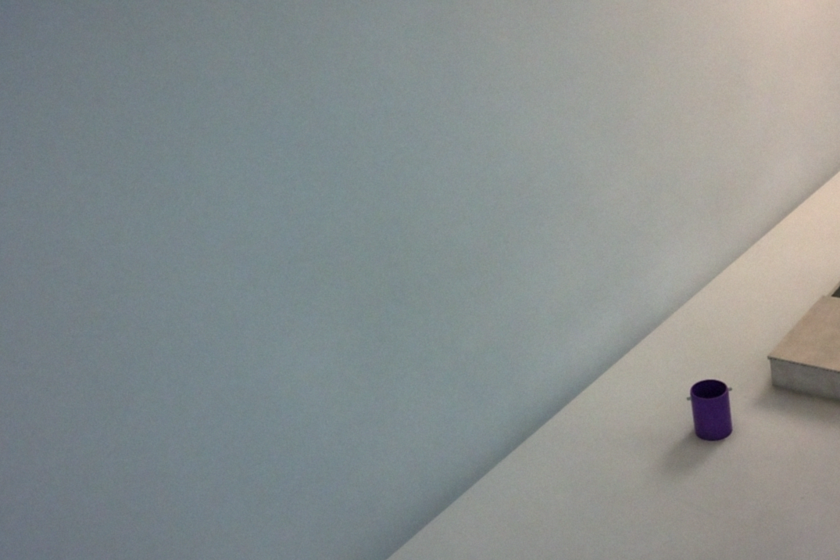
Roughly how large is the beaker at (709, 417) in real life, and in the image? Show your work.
Real size ≈ 8.2 cm
Opposite edges: (709, 379), (710, 441)
Size in pixels = √((710 - 709)² + (441 - 379)²) = 62 px
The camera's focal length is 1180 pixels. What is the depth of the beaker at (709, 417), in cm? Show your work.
Depth = focal length × real size / size in pixels = 1180 × 8.2 / 62 = 156.1 cm
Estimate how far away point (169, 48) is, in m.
1.135
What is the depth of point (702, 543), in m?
1.399
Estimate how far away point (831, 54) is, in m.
2.111
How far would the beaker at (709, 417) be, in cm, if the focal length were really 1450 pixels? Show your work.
Depth = focal length × real size / size in pixels = 1450 × 8.2 / 62 = 191.8 cm
